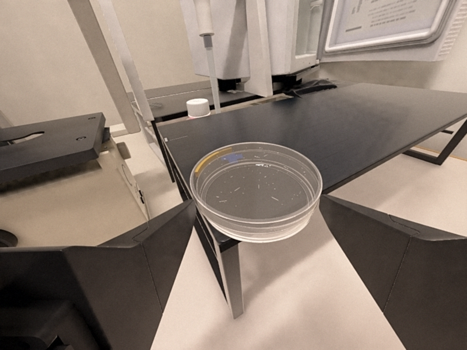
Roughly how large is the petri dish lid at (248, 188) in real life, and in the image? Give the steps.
True span ≈ 8.4 cm
Endpoints: (190, 188), (322, 188)
Span in the image = 322 − 190 = 132 px
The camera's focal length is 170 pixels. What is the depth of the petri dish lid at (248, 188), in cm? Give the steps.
Distance from the camera = focal length × true span / span in the image = 170 × 8.4 / 132 = 10.8 cm
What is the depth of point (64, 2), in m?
0.50
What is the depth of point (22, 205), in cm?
18.1
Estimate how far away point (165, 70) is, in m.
0.72
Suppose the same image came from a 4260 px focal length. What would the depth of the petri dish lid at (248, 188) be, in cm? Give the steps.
Distance from the camera = focal length × true span / span in the image = 4260 × 8.4 / 132 = 271.1 cm
